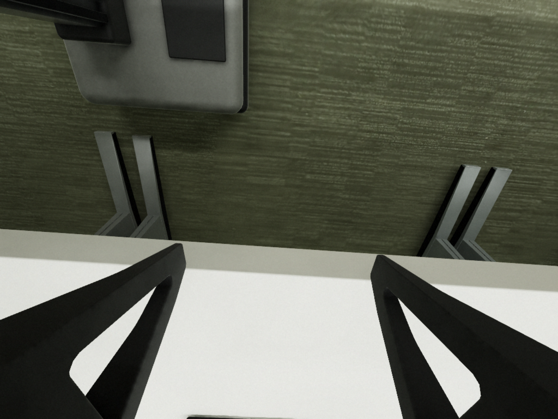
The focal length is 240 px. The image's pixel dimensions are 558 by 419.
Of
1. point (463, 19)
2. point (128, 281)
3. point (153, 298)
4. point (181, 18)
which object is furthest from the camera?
point (463, 19)

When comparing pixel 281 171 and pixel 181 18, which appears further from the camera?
pixel 281 171

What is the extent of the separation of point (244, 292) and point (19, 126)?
127.8 cm

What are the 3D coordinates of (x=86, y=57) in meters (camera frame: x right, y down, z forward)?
(-0.512, -0.405, 0.648)

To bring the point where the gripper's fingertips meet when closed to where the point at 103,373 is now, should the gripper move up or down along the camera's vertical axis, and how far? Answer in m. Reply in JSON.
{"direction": "down", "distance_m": 0.032}

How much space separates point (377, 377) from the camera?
23.5 centimetres

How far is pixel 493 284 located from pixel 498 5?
3.302 ft

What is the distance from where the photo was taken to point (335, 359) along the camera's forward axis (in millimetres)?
220

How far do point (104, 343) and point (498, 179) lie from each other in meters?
1.300

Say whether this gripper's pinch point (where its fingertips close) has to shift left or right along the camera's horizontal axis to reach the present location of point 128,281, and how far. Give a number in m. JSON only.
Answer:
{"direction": "left", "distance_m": 0.046}

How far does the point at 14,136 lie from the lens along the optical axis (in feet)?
3.109

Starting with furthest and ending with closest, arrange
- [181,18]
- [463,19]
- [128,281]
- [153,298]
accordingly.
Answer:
[463,19] → [181,18] → [153,298] → [128,281]

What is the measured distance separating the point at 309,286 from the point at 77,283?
0.164 meters

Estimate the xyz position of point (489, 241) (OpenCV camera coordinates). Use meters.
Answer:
(1.023, 0.155, 1.187)

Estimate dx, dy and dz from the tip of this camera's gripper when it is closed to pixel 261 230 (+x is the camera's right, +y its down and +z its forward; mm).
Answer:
(-82, 77, 1051)

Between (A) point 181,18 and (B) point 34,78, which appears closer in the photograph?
(A) point 181,18

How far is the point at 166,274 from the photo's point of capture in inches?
3.82

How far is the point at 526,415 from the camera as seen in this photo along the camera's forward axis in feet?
0.152

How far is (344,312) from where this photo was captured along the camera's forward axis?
187mm

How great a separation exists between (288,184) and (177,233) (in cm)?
59.3

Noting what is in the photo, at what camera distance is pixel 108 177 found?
970 mm

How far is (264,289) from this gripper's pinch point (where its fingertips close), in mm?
69

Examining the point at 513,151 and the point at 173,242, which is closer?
the point at 173,242

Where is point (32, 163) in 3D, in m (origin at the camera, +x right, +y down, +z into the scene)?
(-1.013, -0.190, 1.004)

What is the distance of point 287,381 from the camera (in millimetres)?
241

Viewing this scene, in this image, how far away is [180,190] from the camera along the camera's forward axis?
1061 millimetres

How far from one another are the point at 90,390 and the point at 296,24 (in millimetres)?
940
